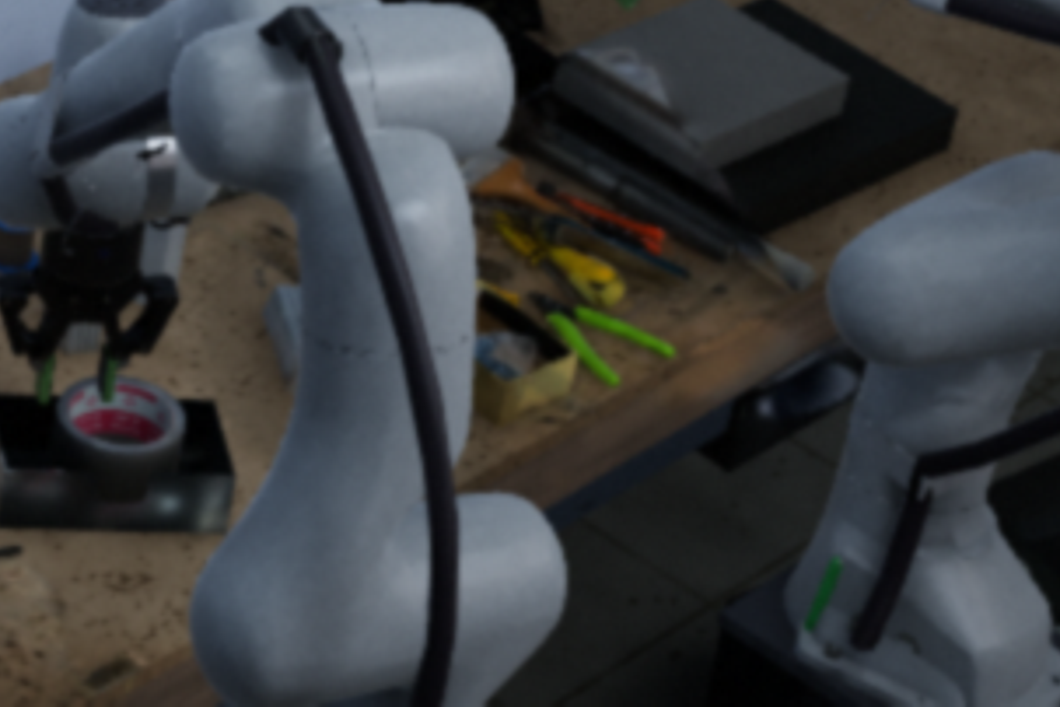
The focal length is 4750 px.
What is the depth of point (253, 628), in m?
2.953
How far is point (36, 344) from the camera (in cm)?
356.5
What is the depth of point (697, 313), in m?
3.984
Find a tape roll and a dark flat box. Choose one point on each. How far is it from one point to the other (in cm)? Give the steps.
Tape roll: at (78, 425), depth ~ 366.9 cm
Dark flat box: at (907, 134), depth ~ 419.2 cm
Gap across the image ~ 75.9 cm
Depth gap = 419.2 - 366.9 = 52.3 cm
Total distance = sqrt(gap across the image**2 + depth gap**2) = sqrt(75.9**2 + 52.3**2) = 92.2 cm
